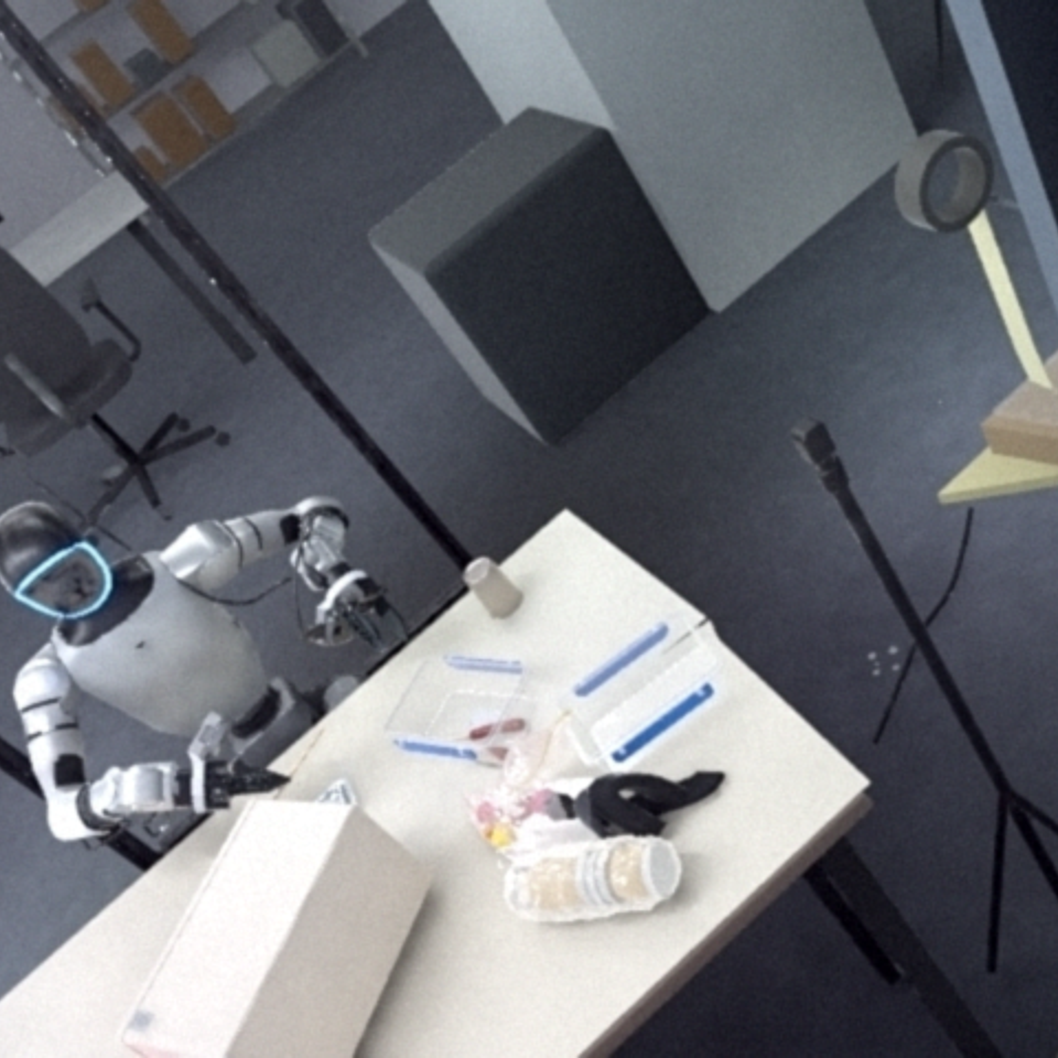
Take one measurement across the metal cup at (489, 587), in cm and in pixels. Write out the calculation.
Actual size ~ 9.4 cm
Endpoints: (468, 566), (514, 612)
Size in the image = sqrt((514 - 468)**2 + (612 - 566)**2) = 65 px
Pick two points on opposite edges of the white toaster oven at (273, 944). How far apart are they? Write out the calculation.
Actual size ~ 24.0 cm
Endpoints: (192, 899), (376, 1002)
Size in the image = sqrt((376 - 192)**2 + (1002 - 899)**2) = 211 px
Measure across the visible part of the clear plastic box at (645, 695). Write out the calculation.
Actual size ~ 20.1 cm
Endpoints: (575, 747), (712, 646)
Size in the image = sqrt((712 - 575)**2 + (747 - 646)**2) = 170 px
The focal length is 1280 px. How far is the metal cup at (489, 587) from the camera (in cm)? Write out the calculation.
Depth = focal length * actual size / size in the image = 1280 * 9.4 / 65 = 185.1 cm
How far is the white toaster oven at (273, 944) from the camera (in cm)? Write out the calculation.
Depth = focal length * actual size / size in the image = 1280 * 24.0 / 211 = 145.6 cm
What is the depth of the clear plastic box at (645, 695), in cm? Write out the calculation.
Depth = focal length * actual size / size in the image = 1280 * 20.1 / 170 = 151.3 cm
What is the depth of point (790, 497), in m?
2.952
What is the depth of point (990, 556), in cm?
253.7
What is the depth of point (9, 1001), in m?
1.789
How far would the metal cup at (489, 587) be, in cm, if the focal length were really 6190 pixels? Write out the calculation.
Depth = focal length * actual size / size in the image = 6190 * 9.4 / 65 = 895.2 cm
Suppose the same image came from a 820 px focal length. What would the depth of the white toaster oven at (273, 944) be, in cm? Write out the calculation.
Depth = focal length * actual size / size in the image = 820 * 24.0 / 211 = 93.3 cm
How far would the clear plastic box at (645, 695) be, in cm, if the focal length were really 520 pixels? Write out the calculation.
Depth = focal length * actual size / size in the image = 520 * 20.1 / 170 = 61.5 cm
